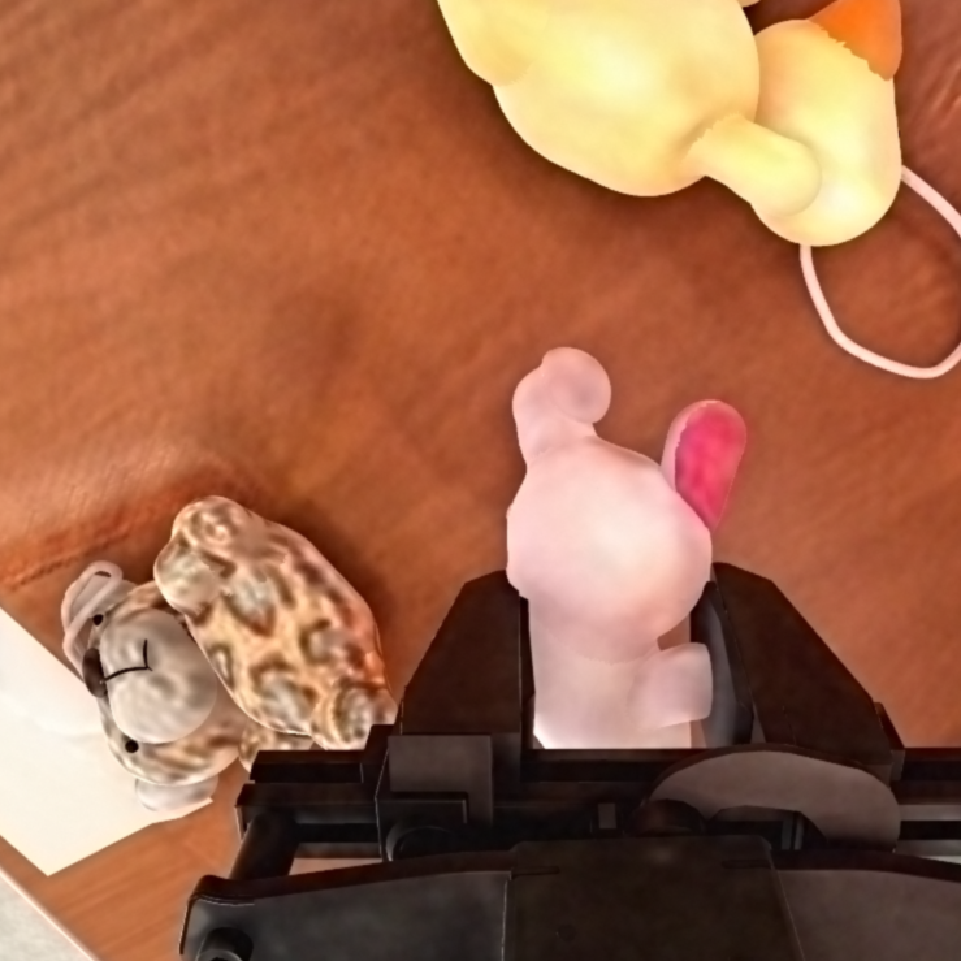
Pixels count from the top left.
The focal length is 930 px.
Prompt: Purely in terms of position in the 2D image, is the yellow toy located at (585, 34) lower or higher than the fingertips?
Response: Higher

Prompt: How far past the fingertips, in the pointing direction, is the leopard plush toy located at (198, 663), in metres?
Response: 0.01 metres

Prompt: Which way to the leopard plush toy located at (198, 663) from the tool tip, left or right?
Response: Left

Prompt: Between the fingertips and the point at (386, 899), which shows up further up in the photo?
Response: The fingertips

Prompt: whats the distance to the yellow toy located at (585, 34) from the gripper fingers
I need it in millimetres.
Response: 93 millimetres

